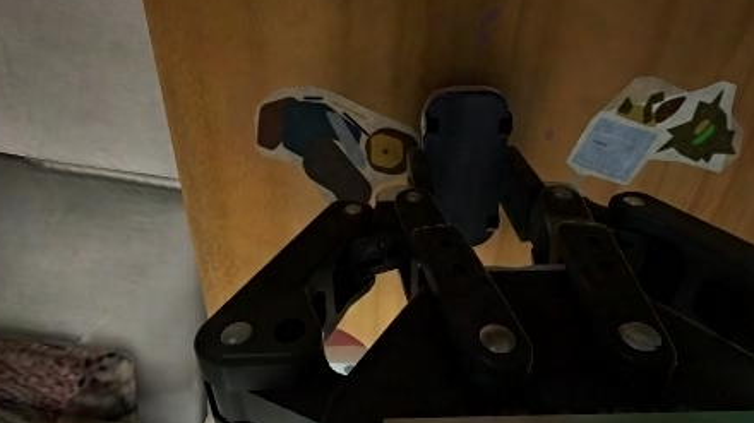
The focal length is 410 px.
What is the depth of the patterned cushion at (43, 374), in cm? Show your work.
Actual span ≈ 14.7 cm
Edge pixels: (38, 407), (49, 344)
Apparent span = √((49 − 38)² + (407 − 344)²) = 64 px
Distance = focal length × actual span ÷ apparent span = 410 × 14.7 ÷ 64 = 94.2 cm
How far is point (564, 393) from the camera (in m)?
0.07
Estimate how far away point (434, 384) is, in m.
0.07
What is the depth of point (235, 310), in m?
0.08
